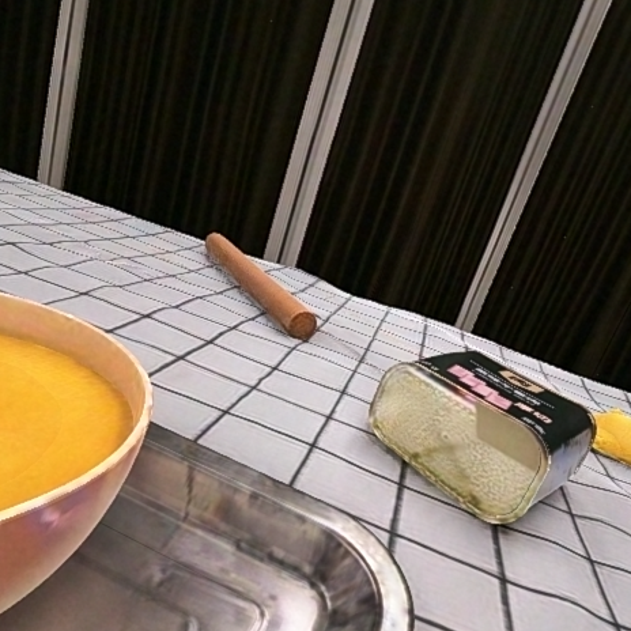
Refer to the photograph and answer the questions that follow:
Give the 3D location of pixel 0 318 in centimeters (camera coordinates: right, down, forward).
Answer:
(-10.4, 0.2, 16.6)

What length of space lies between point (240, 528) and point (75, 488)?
0.280ft

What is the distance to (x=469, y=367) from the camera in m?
0.267

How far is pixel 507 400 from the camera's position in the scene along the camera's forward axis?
9.29 inches

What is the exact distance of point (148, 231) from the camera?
0.580 metres

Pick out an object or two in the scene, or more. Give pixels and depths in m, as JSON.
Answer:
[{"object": "brown cylindrical stick", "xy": [272, 293], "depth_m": 0.413}]

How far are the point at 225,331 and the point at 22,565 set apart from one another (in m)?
0.261

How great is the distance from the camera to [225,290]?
45.4 cm

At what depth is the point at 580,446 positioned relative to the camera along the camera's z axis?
24.1cm

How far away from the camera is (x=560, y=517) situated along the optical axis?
0.801 ft

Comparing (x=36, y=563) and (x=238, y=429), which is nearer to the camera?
(x=36, y=563)

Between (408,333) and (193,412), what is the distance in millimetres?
309

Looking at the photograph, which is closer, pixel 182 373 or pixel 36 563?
pixel 36 563

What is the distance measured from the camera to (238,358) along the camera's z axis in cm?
31.7

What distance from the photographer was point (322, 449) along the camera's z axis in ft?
0.781

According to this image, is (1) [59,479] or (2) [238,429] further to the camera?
(2) [238,429]

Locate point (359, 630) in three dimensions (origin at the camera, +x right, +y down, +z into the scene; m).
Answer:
(0.013, 0.090, 0.131)

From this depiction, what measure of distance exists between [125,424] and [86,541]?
45 mm
